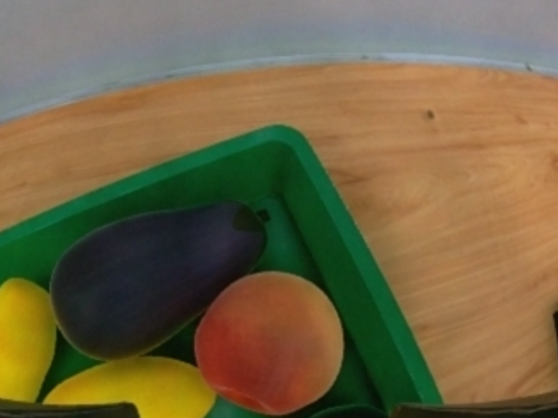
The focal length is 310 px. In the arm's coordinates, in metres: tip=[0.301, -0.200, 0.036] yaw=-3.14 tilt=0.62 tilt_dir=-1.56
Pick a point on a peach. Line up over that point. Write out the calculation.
Peach: pixel (289, 330)
Going straight down, the gripper lands at: (265, 391)
Gap right in the picture ≈ 0.009 m
Gap up in the picture ≈ 0.028 m
Picture right, in the arm's axes = (cos(yaw), sin(yaw)) = (cos(-3.14), sin(-3.14)) = (-1.000, -0.002)
Picture up, in the arm's axes = (-sin(yaw), cos(yaw)) = (0.002, -1.000)
Move = gap right × picture right + gap up × picture up = 0.009 × (-1.000, -0.002) + 0.028 × (0.002, -1.000) = (-0.009, -0.028) m
Goal = tip + move = (0.301, -0.200) + (-0.009, -0.028) = (0.292, -0.228) m
Length of the move = √((-0.009)² + (-0.028)²) = 0.029 m
Already lined up (within 0.02 m)? 0.029 ≥ 0.02, so no
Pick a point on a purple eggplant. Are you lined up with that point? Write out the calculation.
Purple eggplant: pixel (171, 255)
Going straight down, the gripper lands at: (265, 391)
Gap right in the picture ≈ -0.046 m
Gap up in the picture ≈ 0.062 m
Picture right, in the arm's axes = (cos(yaw), sin(yaw)) = (cos(-3.14), sin(-3.14)) = (-1.000, -0.002)
Picture up, in the arm's axes = (-sin(yaw), cos(yaw)) = (0.002, -1.000)
Move = gap right × picture right + gap up × picture up = -0.046 × (-1.000, -0.002) + 0.062 × (0.002, -1.000) = (0.046, -0.062) m
Goal = tip + move = (0.301, -0.200) + (0.046, -0.062) = (0.347, -0.262) m
Length of the move = √(0.046² + (-0.062)²) = 0.077 m
Lined up (within 0.02 m)? 0.077 ≥ 0.02, so no
